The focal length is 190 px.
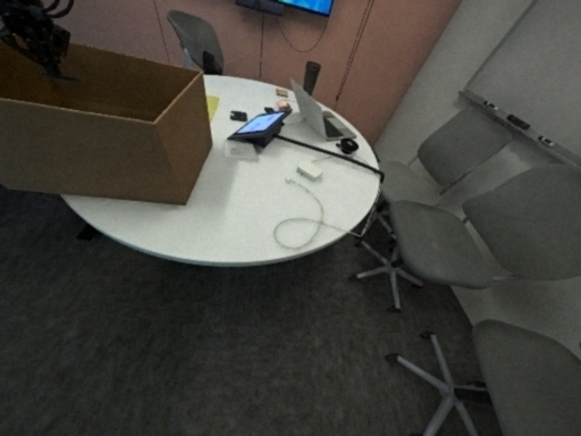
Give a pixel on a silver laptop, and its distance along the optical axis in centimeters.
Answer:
[335, 128], 107.4 centimeters

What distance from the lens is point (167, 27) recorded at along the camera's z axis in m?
1.67

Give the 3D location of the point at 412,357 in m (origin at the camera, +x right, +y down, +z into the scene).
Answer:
(0.728, 0.829, 1.106)

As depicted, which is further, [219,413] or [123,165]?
[219,413]

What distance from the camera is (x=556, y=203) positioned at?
0.80 metres

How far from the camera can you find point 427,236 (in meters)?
0.96

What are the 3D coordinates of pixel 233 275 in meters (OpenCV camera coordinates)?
(-0.368, 0.368, 1.191)

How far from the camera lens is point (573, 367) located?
690 mm

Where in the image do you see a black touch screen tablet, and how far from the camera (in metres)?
(267,128), 0.769 metres

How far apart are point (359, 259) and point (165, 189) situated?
4.406 ft

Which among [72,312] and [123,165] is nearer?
[123,165]

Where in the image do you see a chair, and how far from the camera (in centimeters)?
(463,156), 120.6 centimeters

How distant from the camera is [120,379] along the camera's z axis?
82.6cm

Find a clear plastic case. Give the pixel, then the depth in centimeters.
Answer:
[229, 153], 76.0 centimeters

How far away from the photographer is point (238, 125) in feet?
3.04

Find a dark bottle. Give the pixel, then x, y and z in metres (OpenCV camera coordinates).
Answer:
(309,86), at (0.116, -0.815, 1.152)

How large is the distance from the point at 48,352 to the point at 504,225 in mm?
2236

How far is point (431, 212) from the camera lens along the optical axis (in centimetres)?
108.6

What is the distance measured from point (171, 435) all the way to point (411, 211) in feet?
5.01

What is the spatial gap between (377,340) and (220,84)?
1.85m

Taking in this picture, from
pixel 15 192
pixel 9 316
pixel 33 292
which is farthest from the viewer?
pixel 15 192

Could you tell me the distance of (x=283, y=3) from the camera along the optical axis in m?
1.49
